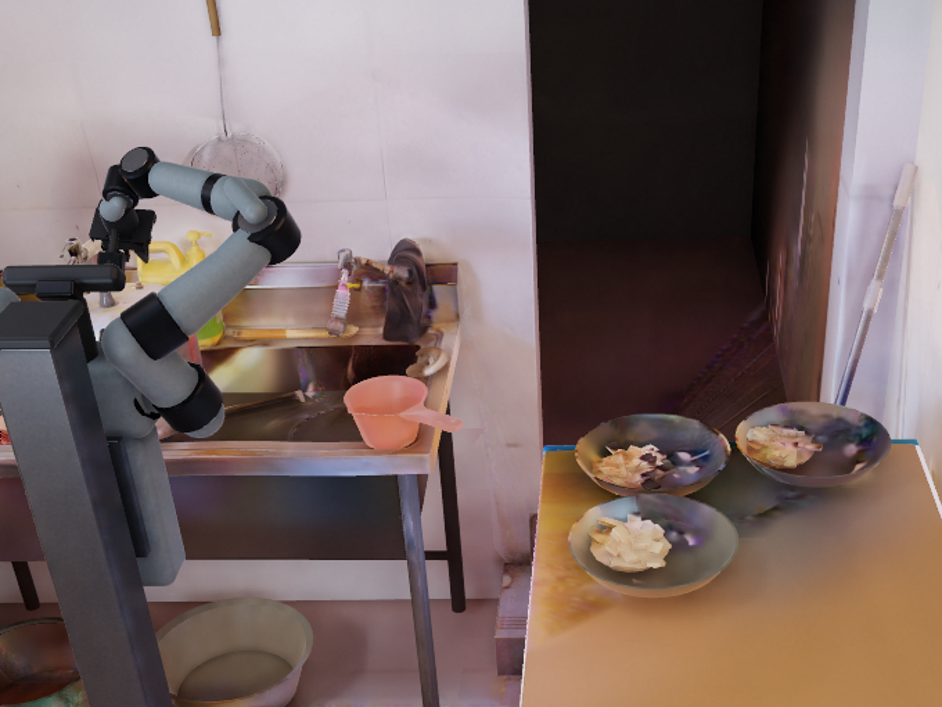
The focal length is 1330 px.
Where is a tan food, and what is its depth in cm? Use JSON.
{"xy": [772, 449], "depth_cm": 217.7}
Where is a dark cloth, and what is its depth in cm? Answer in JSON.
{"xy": [407, 293], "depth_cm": 278.1}
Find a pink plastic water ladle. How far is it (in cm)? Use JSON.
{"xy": [391, 411], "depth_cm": 249.9}
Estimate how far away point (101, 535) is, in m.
2.007
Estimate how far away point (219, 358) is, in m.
2.841
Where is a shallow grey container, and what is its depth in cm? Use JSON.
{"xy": [708, 539], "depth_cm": 200.4}
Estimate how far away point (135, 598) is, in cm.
213.8
